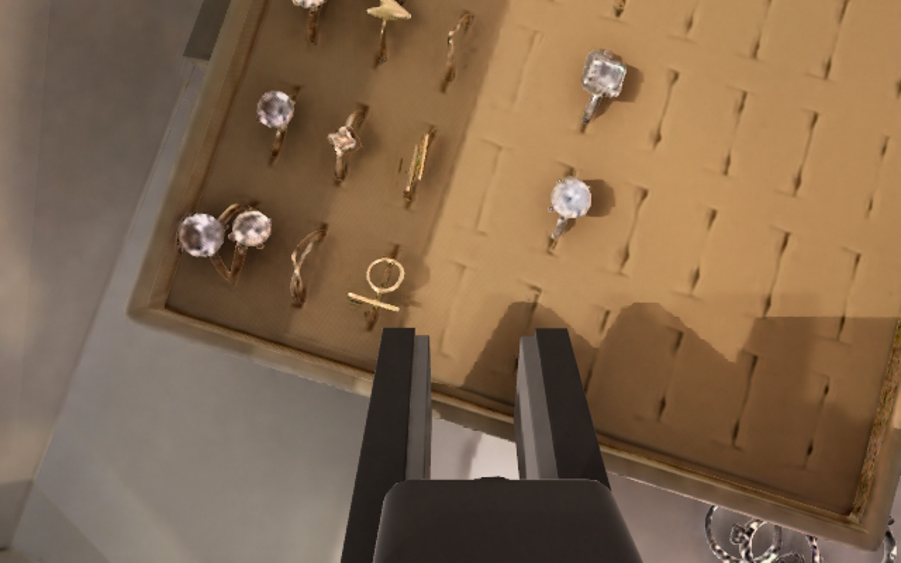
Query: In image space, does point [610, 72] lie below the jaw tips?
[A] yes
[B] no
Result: B
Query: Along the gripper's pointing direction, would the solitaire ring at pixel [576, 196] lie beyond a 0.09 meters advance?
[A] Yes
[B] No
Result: B
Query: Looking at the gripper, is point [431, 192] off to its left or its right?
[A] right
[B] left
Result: B
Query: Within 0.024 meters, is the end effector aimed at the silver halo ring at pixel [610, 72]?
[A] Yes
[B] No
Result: B
